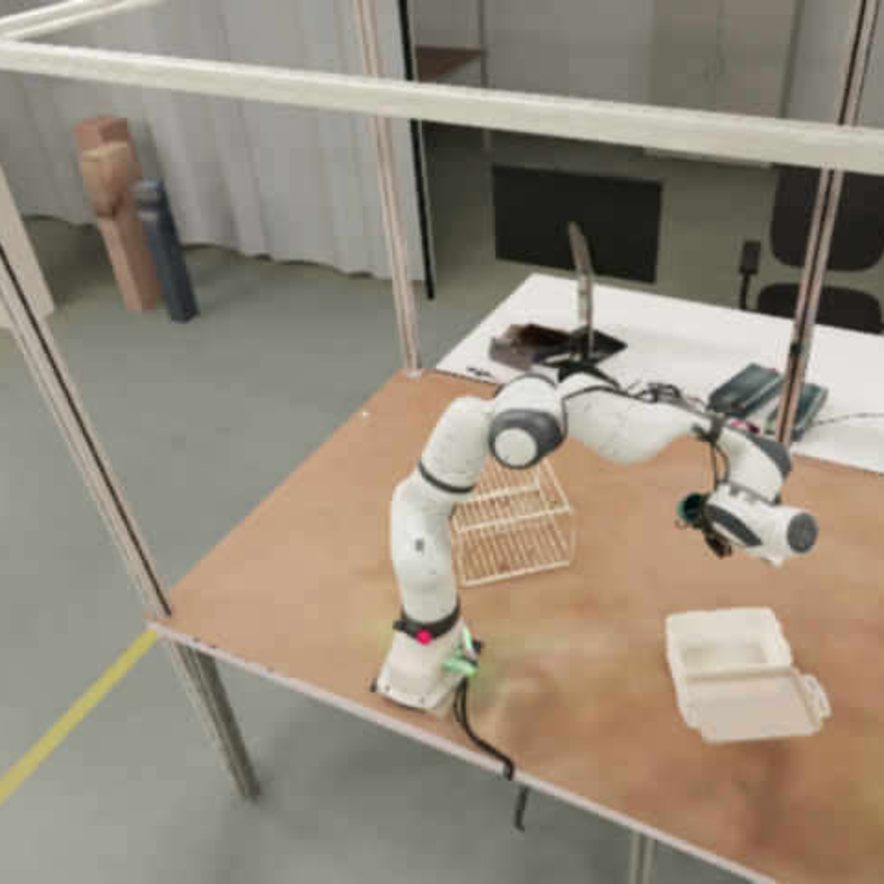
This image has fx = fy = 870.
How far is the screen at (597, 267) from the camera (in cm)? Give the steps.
Physical size ≈ 52.0 cm
Endpoints: (495, 256), (657, 274)
Size in the image = √((657 - 495)² + (274 - 256)²) = 163 px
Distance from the camera = focal length · physical size / size in the image = 870 · 52.0 / 163 = 277.5 cm
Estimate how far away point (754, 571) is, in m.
2.010
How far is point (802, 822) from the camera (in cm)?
152.2
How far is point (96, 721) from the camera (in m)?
2.615
